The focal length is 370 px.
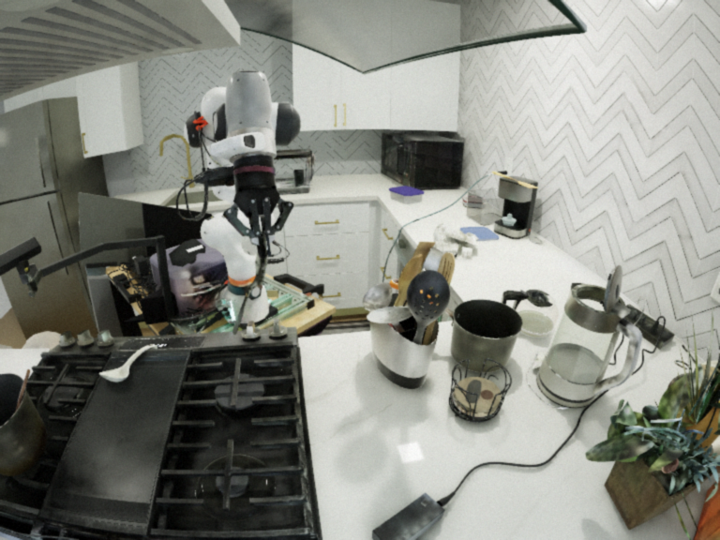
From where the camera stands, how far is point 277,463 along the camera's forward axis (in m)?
0.616

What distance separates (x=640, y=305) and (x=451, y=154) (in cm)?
154.4

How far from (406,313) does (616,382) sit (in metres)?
0.472

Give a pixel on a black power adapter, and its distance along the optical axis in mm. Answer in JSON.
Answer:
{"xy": [417, 518], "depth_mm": 470}

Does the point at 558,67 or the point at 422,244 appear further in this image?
the point at 558,67

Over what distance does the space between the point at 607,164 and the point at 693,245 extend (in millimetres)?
473

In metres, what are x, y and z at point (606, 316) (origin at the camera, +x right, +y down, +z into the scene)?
(0.471, 0.089, 0.600)

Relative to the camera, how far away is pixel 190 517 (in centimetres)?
49.0

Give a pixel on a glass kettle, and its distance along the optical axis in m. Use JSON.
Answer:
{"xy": [572, 373], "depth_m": 0.667}

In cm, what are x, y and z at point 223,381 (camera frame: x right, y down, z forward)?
(-29.4, 24.0, 74.1)

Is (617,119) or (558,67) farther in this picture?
(558,67)

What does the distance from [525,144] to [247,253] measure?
1.404 metres

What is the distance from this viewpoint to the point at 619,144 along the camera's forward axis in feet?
3.472

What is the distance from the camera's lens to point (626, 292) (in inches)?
43.45

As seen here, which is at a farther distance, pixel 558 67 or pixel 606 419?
pixel 558 67

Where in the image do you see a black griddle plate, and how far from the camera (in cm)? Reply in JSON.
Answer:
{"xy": [123, 491], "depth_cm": 46.7}

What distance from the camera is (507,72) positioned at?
168.2 centimetres

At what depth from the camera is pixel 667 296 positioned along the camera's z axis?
91.1 centimetres

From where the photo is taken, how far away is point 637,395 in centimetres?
69.2

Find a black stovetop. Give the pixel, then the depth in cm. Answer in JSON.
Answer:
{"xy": [297, 499], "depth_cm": 50.0}

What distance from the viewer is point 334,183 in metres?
2.496

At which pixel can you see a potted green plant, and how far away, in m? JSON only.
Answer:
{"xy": [653, 479], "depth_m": 0.373}
